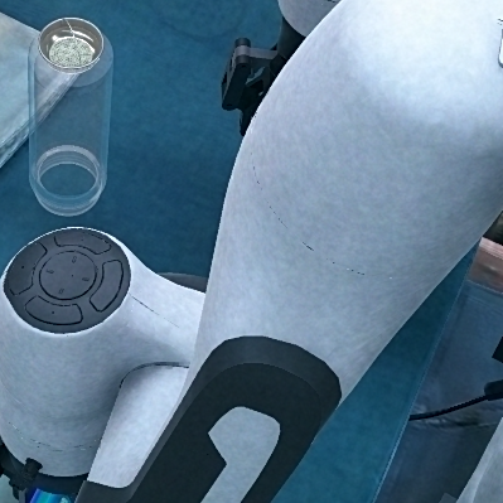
How wide does the hand have to open to take the small silver tea strainer? A rough figure will do.
0.05 m

How far off is the clear bottle from whoever took this picture? A rough figure will do.
1.12 m

For the log: distance between the small silver tea strainer near (x=73, y=48) and the clear bottle near (x=57, y=97)? A rough figure will do.
0.04 m

